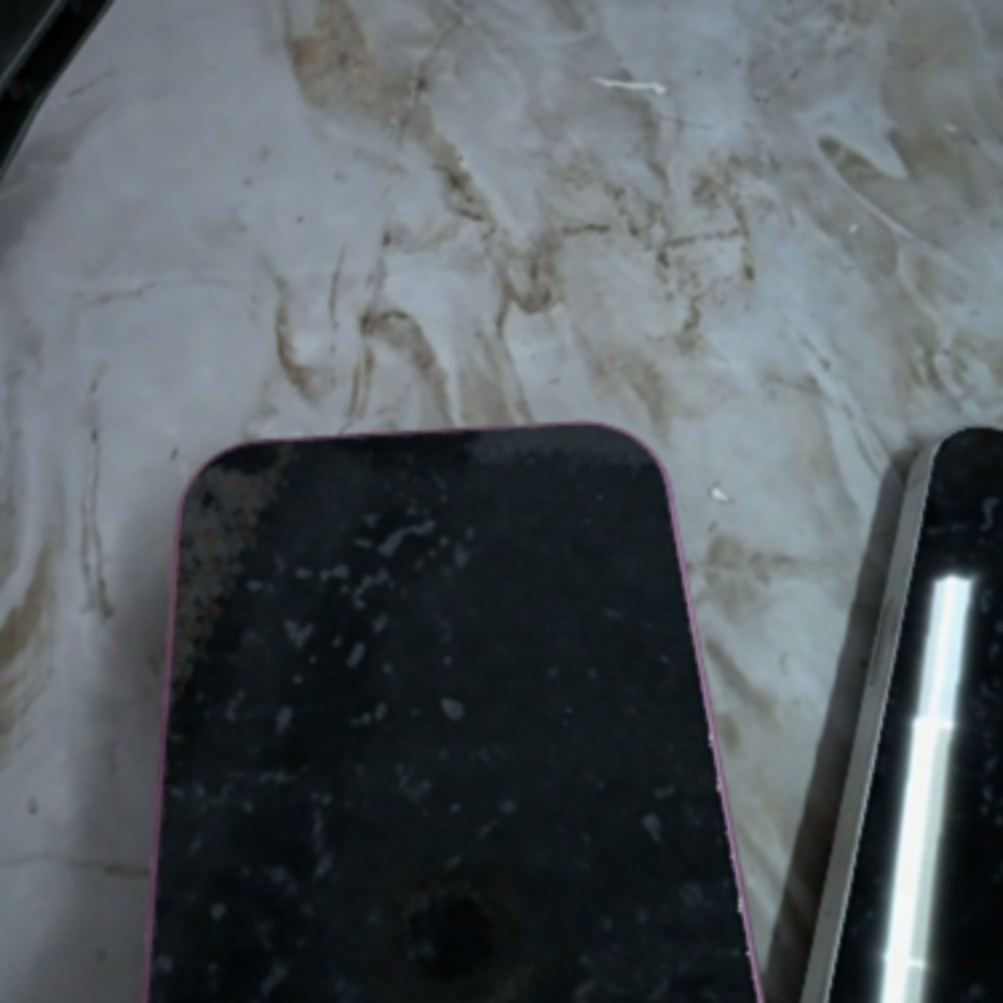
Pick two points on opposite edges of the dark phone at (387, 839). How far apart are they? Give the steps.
True span: about 7.1 cm
Edge pixels: (152, 839), (734, 839)
Span in the image = 734 - 152 = 582 px
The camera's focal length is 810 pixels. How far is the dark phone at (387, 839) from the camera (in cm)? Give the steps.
Depth = focal length * true span / span in the image = 810 * 7.1 / 582 = 9.9 cm
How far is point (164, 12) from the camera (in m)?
0.206
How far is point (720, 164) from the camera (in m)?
0.190
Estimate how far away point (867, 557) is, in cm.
16.0
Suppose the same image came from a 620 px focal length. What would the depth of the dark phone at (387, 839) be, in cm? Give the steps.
Depth = focal length * true span / span in the image = 620 * 7.1 / 582 = 7.6 cm
